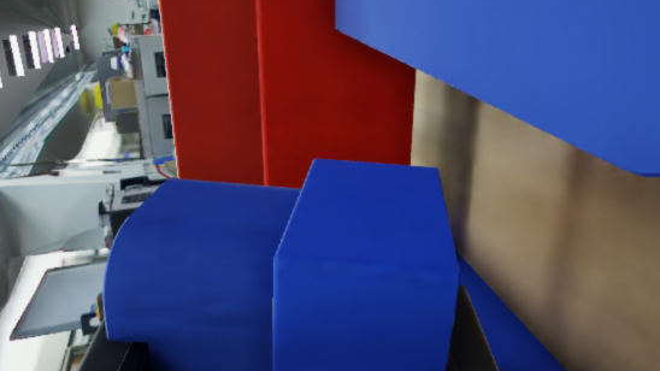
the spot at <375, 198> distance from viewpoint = 0.071 m
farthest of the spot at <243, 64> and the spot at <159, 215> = the spot at <243, 64>
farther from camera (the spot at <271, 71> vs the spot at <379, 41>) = the spot at <271, 71>
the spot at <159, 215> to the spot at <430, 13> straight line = 0.048 m
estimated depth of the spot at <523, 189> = 0.130 m
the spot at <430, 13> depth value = 0.080 m
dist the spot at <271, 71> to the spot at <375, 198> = 0.061 m
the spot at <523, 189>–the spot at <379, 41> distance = 0.055 m
